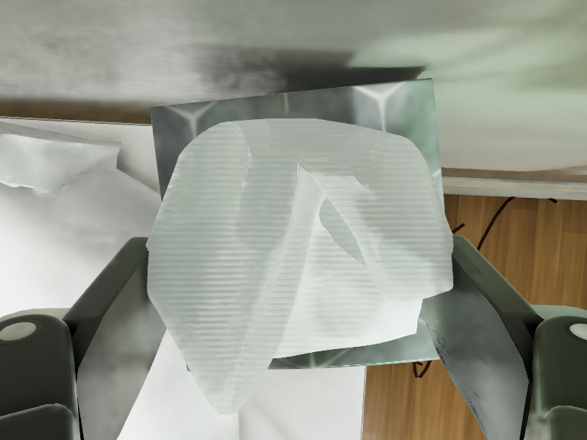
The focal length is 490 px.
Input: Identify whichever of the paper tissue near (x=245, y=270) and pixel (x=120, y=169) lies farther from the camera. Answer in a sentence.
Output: Measured from the camera, the farther of the paper tissue near (x=245, y=270) and pixel (x=120, y=169) is pixel (x=120, y=169).
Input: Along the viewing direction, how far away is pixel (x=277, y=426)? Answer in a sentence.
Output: The estimated depth of pixel (x=277, y=426) from the camera is 12.7 inches.
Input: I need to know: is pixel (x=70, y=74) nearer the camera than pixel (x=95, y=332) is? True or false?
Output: False
